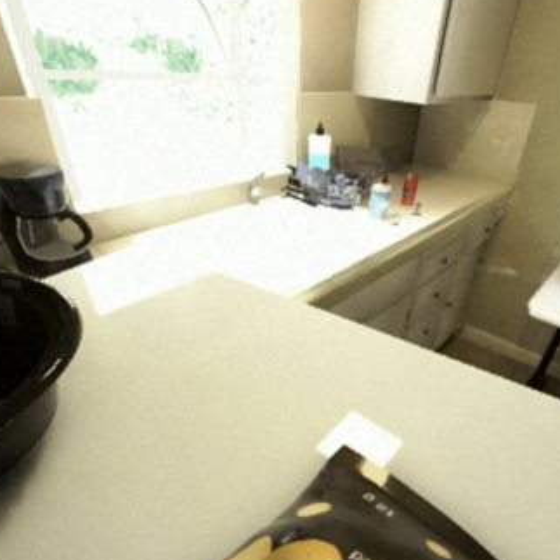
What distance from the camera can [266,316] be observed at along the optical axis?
333mm

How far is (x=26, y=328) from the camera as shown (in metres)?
0.274

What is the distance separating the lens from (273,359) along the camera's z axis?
282 mm

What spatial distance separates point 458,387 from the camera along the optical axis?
24.9 cm

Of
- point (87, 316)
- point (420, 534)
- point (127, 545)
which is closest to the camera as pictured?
point (420, 534)

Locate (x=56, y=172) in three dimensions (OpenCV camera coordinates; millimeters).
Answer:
(-469, -212, 995)

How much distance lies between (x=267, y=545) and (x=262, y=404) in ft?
0.380

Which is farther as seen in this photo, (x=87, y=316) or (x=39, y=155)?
(x=39, y=155)

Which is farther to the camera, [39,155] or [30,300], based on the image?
[39,155]

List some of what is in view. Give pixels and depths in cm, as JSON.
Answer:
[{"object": "dish rack", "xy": [351, 188], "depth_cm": 165.0}, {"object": "glass coffee pot", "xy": [42, 234], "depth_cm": 100.5}, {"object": "coffee maker", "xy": [40, 193], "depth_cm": 97.3}]

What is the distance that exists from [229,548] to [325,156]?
60.96 inches

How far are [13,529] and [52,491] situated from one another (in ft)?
0.067

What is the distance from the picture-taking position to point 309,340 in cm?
30.2

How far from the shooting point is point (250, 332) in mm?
314

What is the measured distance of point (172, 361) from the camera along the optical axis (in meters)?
0.285

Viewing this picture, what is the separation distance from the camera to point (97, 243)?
4.093 feet

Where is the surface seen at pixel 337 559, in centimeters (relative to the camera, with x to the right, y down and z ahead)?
(2.0, 9.4, 11.6)

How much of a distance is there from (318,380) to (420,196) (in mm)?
1626
